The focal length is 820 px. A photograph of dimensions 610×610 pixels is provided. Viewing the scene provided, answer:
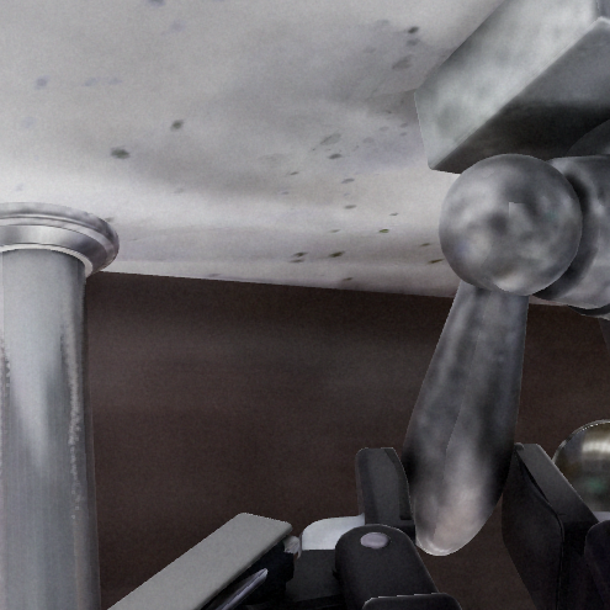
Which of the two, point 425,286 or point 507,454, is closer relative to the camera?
point 507,454

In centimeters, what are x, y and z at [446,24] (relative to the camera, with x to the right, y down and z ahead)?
(2.7, -5.3, 15.9)

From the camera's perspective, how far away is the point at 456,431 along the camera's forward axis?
149 millimetres

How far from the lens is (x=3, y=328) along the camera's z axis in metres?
0.206

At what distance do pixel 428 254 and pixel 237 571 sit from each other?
0.585 ft

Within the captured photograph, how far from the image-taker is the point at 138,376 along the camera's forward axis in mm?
247

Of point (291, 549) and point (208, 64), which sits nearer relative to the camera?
point (291, 549)

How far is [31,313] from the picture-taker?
8.15 inches

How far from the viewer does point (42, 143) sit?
0.183 meters

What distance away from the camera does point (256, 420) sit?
25.9cm

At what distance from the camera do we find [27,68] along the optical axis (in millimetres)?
158

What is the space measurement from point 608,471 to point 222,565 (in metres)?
0.175

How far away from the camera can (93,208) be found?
0.703ft

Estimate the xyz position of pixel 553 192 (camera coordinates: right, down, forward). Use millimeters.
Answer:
(42, -19, 138)

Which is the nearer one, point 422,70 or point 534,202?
point 534,202

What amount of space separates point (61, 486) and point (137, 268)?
81 millimetres

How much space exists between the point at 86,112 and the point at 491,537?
0.198 m

